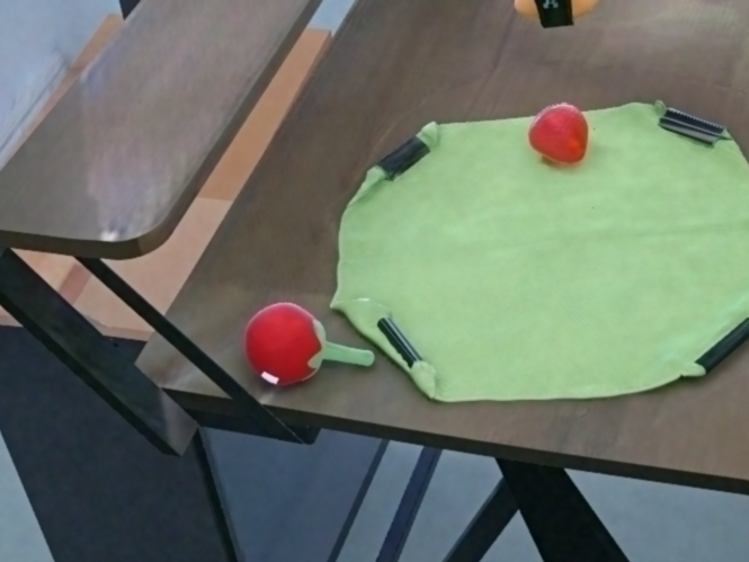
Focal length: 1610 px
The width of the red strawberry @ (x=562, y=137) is 42 millimetres.
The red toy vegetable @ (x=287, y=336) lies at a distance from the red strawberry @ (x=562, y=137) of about 279 millimetres.
